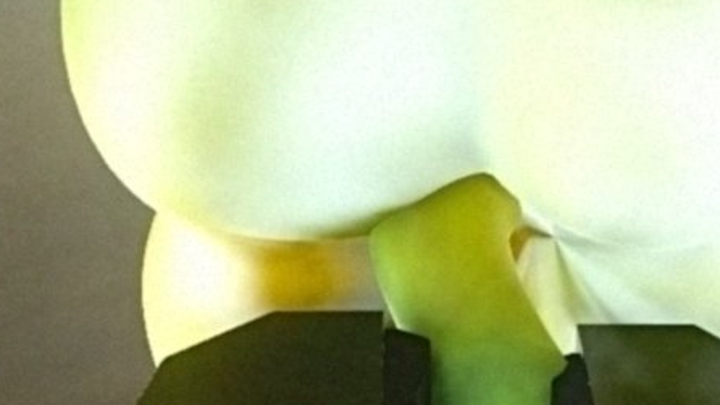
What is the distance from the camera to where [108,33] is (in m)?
0.093

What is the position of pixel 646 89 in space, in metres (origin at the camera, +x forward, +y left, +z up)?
(0.086, -0.013, 0.005)

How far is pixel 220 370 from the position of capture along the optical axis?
0.293ft

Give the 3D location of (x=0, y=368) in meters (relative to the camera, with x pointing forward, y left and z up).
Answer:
(0.209, 0.041, -0.019)

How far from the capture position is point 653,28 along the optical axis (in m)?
0.086

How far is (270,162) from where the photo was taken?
3.61 inches

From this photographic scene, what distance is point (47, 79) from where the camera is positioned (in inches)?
7.22

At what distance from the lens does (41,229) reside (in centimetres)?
19.6

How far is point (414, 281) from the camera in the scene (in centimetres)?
9.5

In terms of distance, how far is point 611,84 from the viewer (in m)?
0.086

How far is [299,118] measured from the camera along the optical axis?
0.296ft
